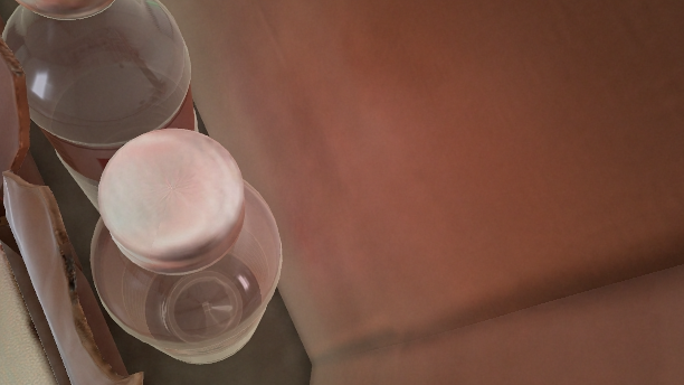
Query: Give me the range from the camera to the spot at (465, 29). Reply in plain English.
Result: The estimated depth of the spot at (465, 29) from the camera is 3.0 inches.
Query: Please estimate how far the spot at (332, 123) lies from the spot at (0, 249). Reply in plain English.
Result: The distance from the spot at (332, 123) to the spot at (0, 249) is 5.2 inches.
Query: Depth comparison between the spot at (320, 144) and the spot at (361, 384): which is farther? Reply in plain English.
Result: Of the spot at (320, 144) and the spot at (361, 384), the camera is farther from the spot at (361, 384).
